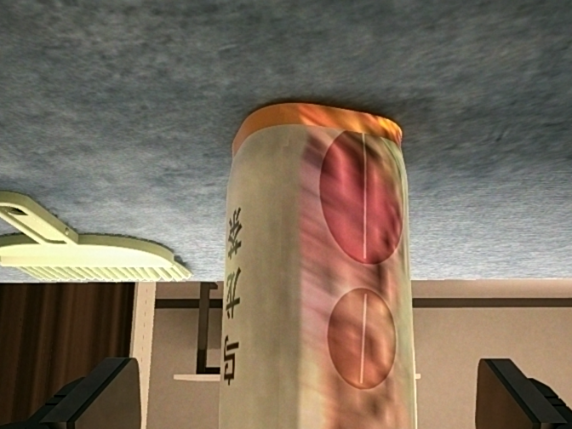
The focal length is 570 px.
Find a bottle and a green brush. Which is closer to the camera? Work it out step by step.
Bottle: at (305, 227), depth ≈ 18.5 cm
Green brush: at (128, 259), depth ≈ 40.2 cm
Comparison: 18.5 < 40.2
Closer: bottle
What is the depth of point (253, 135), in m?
0.20
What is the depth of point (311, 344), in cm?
17.6
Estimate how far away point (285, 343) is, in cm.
17.5
